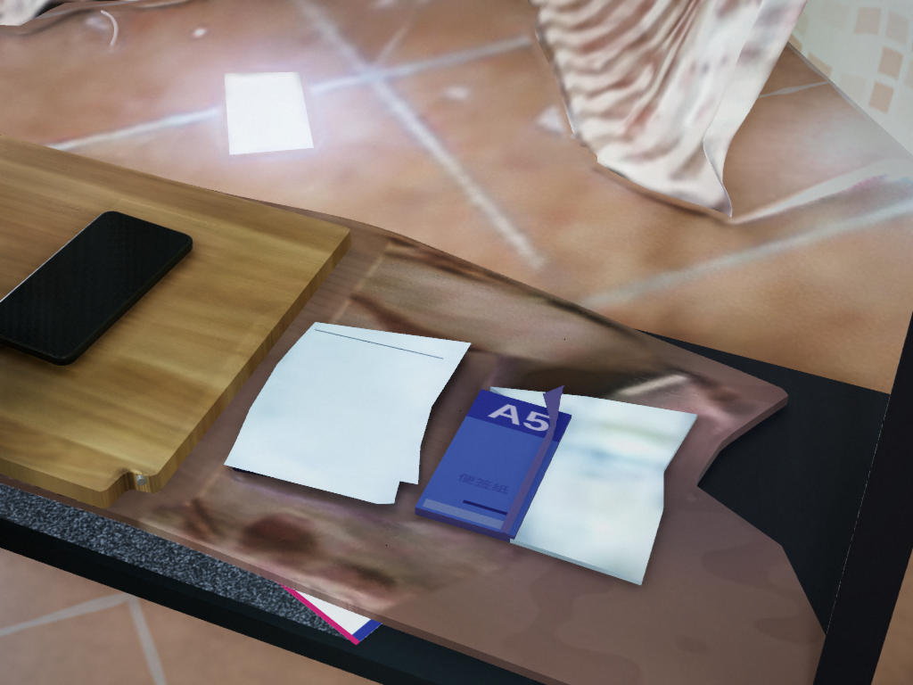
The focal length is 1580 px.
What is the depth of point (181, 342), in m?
1.130
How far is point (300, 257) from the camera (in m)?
1.210
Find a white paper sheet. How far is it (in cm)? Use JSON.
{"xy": [372, 425], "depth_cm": 107.7}
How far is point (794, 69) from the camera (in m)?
2.385
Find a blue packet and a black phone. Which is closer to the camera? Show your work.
Blue packet: pixel (497, 449), depth ≈ 106.5 cm
Black phone: pixel (137, 250), depth ≈ 119.6 cm
Comparison: 106.5 < 119.6
Closer: blue packet
